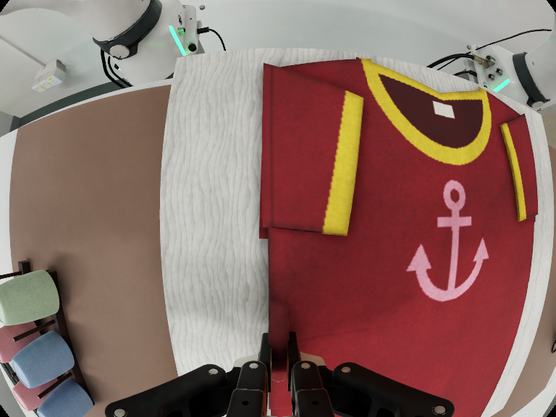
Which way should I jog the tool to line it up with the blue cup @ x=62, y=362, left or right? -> It's left for the blue cup @ x=62, y=362.
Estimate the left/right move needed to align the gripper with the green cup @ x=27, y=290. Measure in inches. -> Around 14.2 inches to the left.
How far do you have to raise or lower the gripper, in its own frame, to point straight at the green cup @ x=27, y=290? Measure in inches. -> Move 1.1 inches down.
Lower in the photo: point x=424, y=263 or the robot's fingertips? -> In the photo, the robot's fingertips appear lower than point x=424, y=263.
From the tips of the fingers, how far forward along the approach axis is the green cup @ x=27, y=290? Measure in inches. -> Roughly 1.8 inches.
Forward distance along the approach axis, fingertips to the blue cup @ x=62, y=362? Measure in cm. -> The blue cup @ x=62, y=362 is 7.6 centimetres ahead.
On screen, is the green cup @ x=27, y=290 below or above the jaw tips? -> In the picture, the green cup @ x=27, y=290 is above the jaw tips.
